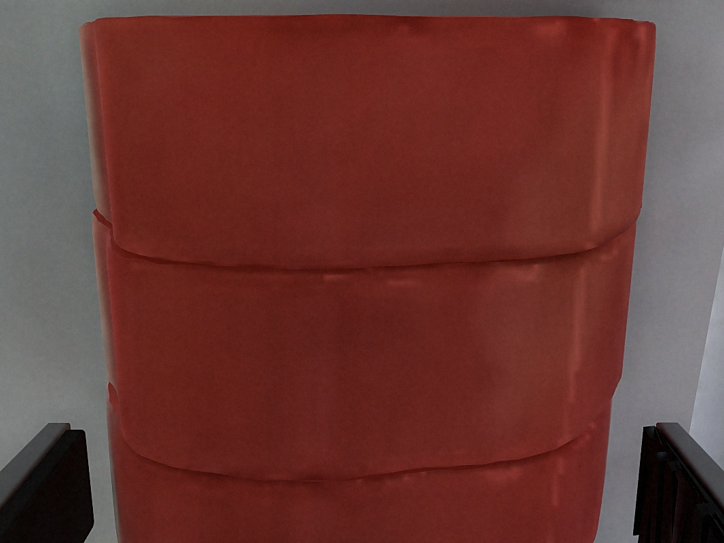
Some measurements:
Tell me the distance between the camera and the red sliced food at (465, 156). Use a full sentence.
As far as I can tell, the red sliced food at (465, 156) is 10.2 centimetres from the camera.
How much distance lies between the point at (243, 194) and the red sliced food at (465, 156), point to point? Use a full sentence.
The estimated distance from the red sliced food at (465, 156) to the point at (243, 194) is 2.8 centimetres.
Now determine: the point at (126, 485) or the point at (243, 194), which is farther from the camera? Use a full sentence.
Checking the point at (126, 485) against the point at (243, 194), the farther from the camera turns out to be the point at (126, 485).
